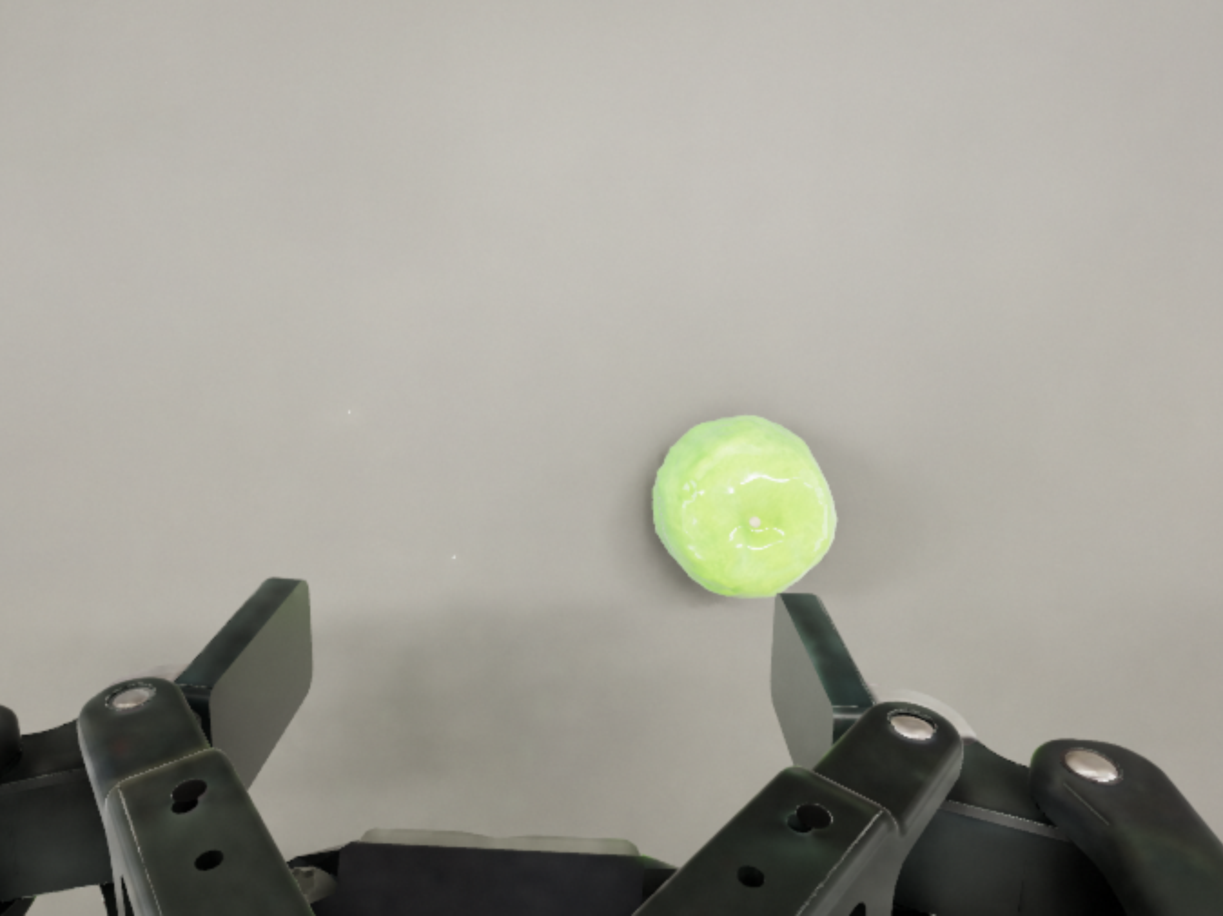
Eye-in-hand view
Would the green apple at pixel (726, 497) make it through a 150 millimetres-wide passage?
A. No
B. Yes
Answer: B.
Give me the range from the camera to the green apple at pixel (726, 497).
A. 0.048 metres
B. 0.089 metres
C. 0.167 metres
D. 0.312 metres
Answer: D.
